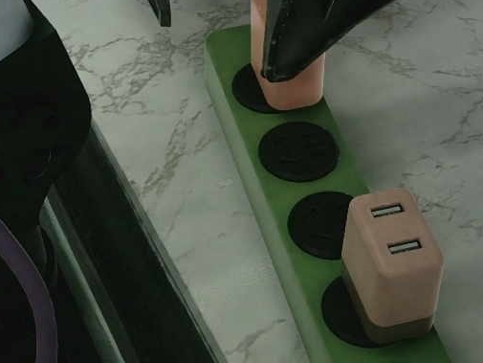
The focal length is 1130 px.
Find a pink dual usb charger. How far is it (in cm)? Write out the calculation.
Location: (386, 257)
Edges: (362, 195), (421, 334)
Size in pixels = √((421 - 362)² + (334 - 195)²) = 151 px
Actual size ≈ 5.9 cm
Distance from the camera = focal length · actual size / size in pixels = 1130 · 5.9 / 151 = 44.2 cm
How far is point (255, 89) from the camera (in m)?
0.539
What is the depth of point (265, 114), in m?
0.531
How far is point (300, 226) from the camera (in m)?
0.480
